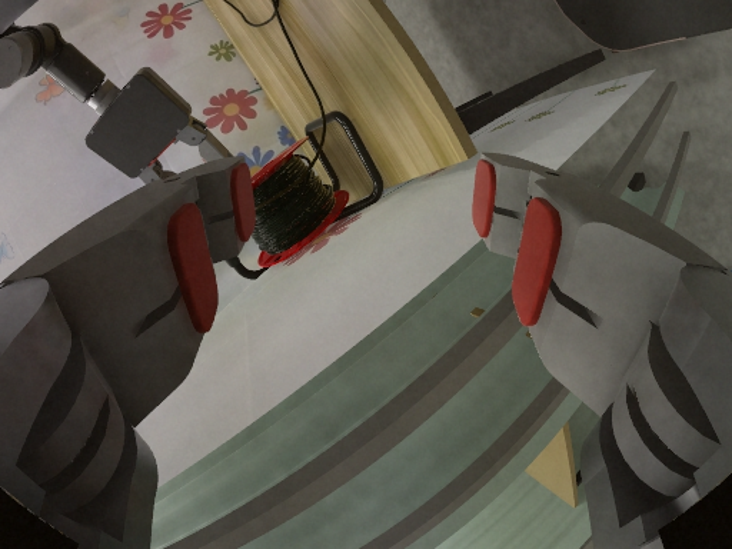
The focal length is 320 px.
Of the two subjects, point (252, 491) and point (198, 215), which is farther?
point (252, 491)

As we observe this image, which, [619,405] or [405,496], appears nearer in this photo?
[619,405]

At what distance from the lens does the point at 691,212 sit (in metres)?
0.57

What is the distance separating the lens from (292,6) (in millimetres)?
386

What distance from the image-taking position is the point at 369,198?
0.59m

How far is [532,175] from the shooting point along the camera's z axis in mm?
87

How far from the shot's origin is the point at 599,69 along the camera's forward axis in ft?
1.93

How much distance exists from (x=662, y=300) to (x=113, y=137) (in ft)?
1.76

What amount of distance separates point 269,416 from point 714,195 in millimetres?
1350

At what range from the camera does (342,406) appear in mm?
571

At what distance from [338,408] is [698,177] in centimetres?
112.6

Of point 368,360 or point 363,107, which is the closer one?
point 363,107

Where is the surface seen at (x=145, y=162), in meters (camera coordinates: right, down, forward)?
(-0.335, -0.170, 0.375)

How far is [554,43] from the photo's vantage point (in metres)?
0.65

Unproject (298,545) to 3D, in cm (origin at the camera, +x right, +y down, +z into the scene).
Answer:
(-10.1, 40.4, 34.0)

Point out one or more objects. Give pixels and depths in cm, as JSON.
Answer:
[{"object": "red cable reel", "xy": [296, 229], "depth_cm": 54.8}]

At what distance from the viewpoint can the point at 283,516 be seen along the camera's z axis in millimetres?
175

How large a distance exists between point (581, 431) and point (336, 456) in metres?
1.43
